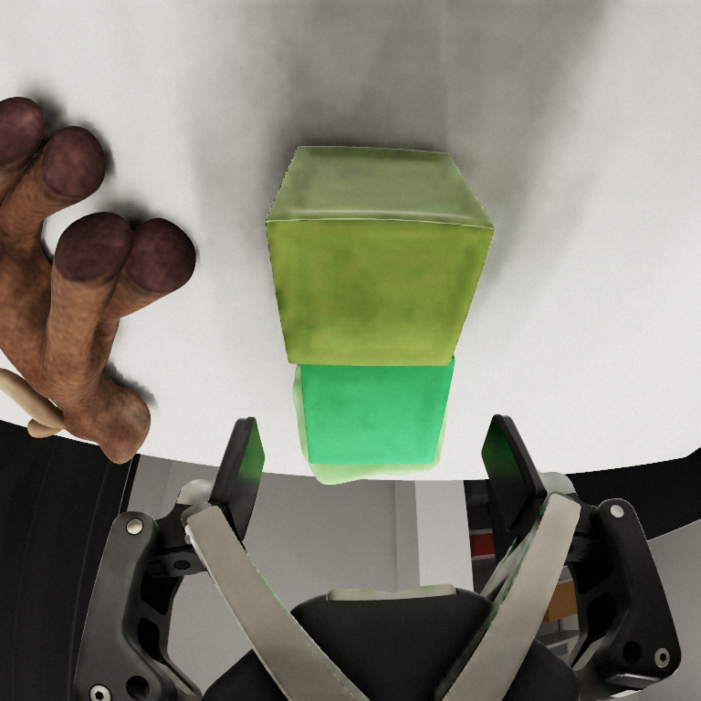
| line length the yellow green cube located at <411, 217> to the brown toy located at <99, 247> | 108 mm |
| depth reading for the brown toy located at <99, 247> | 105 mm |
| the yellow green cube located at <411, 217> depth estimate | 78 mm |
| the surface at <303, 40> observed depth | 82 mm |
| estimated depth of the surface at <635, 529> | 72 mm |
